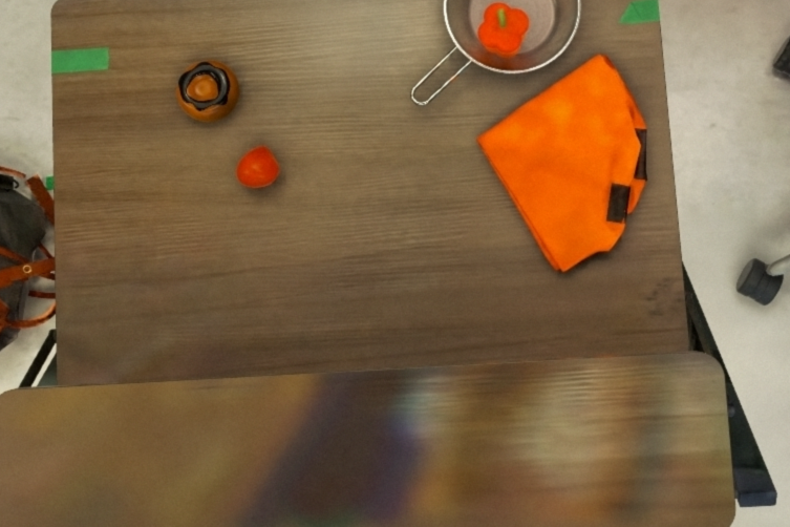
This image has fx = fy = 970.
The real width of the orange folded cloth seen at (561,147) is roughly 15 centimetres.
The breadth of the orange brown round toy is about 6 centimetres.
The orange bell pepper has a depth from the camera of 93 centimetres.
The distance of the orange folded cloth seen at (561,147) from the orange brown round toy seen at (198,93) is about 37 centimetres.
